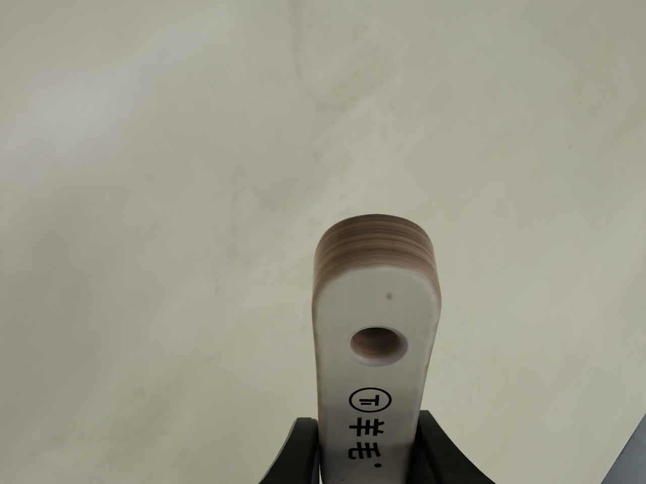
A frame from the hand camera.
Measured from the camera, the paintbrush at column 391, row 269 is 12 centimetres away.
Between point column 428, row 461 and point column 352, row 262, the object deeper in the scene is point column 428, row 461.
The camera sees point column 330, row 255 at a depth of 12 centimetres.
The camera's distance to point column 429, row 419 comes out to 17 centimetres.
